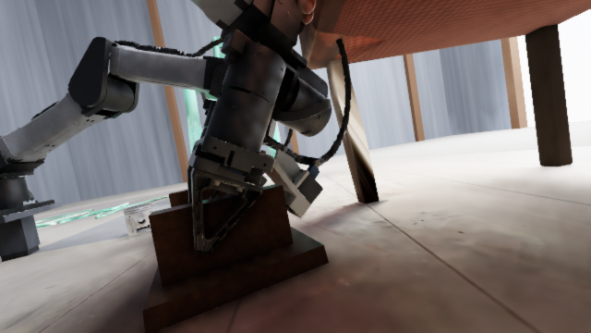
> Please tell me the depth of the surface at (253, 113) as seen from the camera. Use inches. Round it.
9 inches.
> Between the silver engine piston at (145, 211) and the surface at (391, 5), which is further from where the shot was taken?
The silver engine piston at (145, 211).
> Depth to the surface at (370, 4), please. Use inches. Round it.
11 inches.
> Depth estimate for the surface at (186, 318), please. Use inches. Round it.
7 inches.
